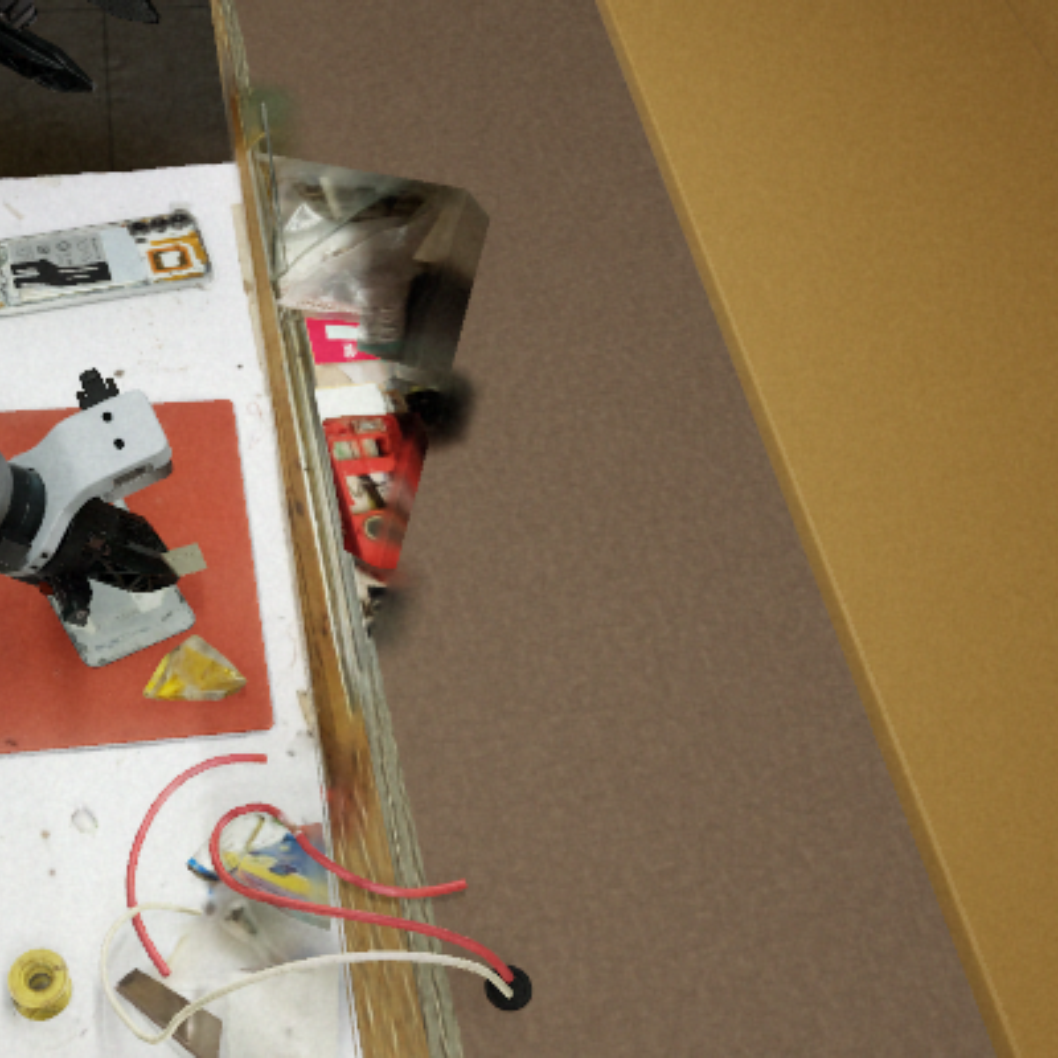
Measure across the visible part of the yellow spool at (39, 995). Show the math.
Real size ≈ 3.5 cm
Edges: (39, 950), (39, 1020)
Size in pixels = 1020 - 950 = 70 px
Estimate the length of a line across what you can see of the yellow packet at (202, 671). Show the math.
Real size ≈ 4.0 cm
Edges: (174, 700), (222, 653)
Size in pixels = sqrt((222 - 174)^2 + (700 - 653)^2) = 67 px
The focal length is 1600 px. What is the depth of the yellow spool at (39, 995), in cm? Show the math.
Distance from the camera = focal length * real size / size in pixels = 1600 * 3.5 / 70 = 80.0 cm
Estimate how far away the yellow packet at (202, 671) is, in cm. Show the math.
Distance from the camera = focal length * real size / size in pixels = 1600 * 4.0 / 67 = 95.5 cm
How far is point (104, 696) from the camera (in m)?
0.926
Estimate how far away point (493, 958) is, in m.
0.783
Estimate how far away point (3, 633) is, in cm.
95.3
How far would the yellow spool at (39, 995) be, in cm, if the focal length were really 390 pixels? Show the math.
Distance from the camera = focal length * real size / size in pixels = 390 * 3.5 / 70 = 19.5 cm
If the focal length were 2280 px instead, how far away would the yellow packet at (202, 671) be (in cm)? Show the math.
Distance from the camera = focal length * real size / size in pixels = 2280 * 4.0 / 67 = 136.1 cm
